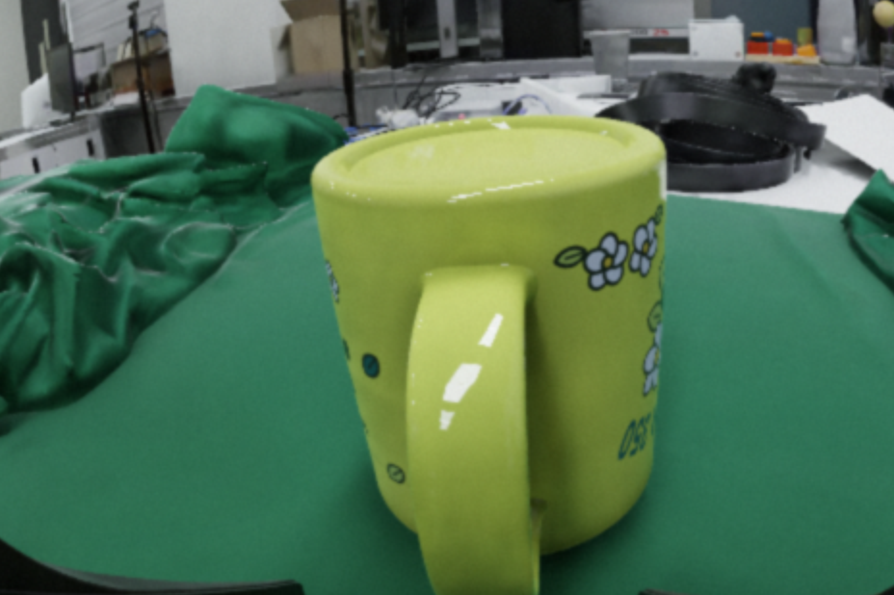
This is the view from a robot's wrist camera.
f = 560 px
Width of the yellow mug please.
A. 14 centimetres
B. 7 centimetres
B
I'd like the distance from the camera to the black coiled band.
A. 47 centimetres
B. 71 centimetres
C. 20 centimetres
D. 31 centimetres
A
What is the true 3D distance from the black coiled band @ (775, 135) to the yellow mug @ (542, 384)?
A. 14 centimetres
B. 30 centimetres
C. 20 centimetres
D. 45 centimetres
D
